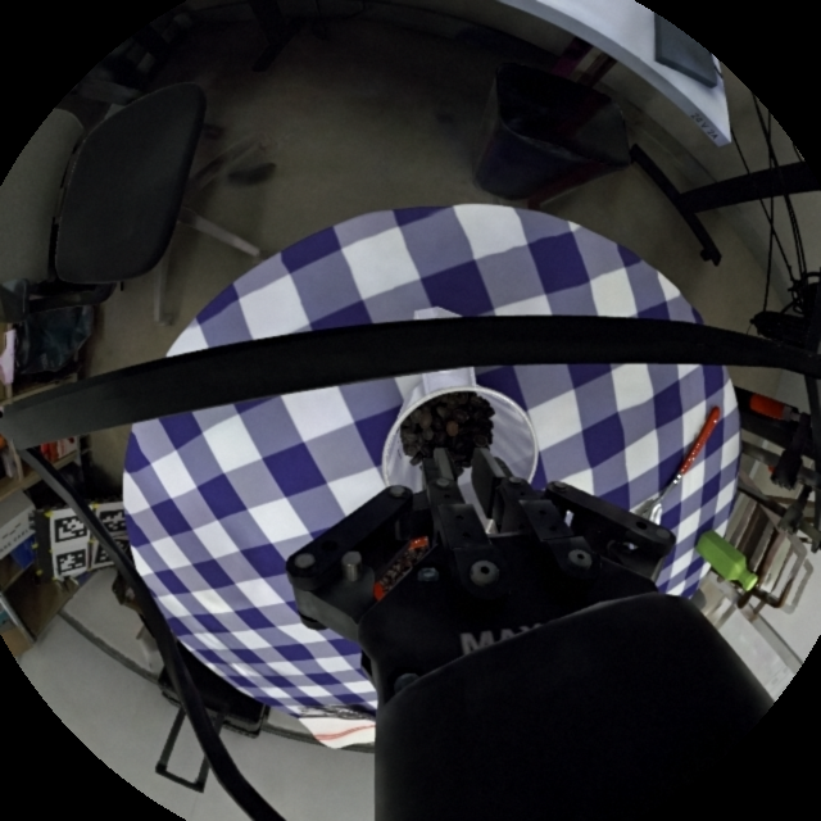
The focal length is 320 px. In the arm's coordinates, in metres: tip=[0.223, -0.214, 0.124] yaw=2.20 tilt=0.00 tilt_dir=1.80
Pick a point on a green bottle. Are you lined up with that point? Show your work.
Green bottle: at (722, 550)
Where the gripper would land: (446, 434)
Gap right in the image ≈ 0.407 m
Gap up in the image ≈ -0.170 m
Image right, in the arm's axes = (cos(yaw), sin(yaw)) = (cos(2.20), sin(2.20)) = (-0.589, 0.808)
Image up, in the arm's axes = (-sin(yaw), cos(yaw)) = (-0.808, -0.589)
Move = gap right × image right + gap up × image up = 0.407 × (-0.589, 0.808) + (-0.170) × (-0.808, -0.589) = (-0.102, 0.429) m
Target = tip + move = (0.223, -0.214) + (-0.102, 0.429) = (0.121, 0.215) m
Length of the move = √((-0.102)² + 0.429²) = 0.441 m
Lined up (within 0.02 m)? 0.441 ≥ 0.02, so no
